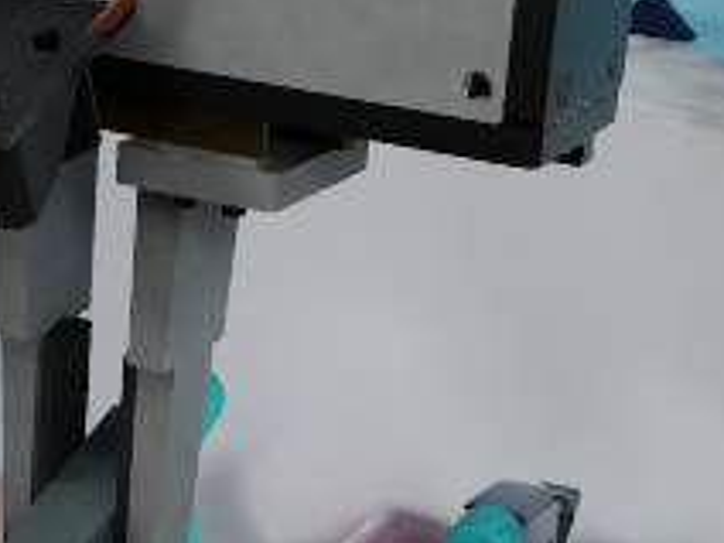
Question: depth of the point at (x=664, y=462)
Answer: 67.3 centimetres

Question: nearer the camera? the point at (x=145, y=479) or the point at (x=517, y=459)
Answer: the point at (x=145, y=479)

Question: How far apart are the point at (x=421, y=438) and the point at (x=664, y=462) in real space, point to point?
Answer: 9.7 centimetres

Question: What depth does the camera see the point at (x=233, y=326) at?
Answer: 75.2 centimetres

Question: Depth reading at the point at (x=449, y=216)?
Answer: 68.8 centimetres

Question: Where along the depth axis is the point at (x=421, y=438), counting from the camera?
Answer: 72.3 centimetres

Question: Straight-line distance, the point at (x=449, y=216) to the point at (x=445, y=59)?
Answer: 41.8 centimetres

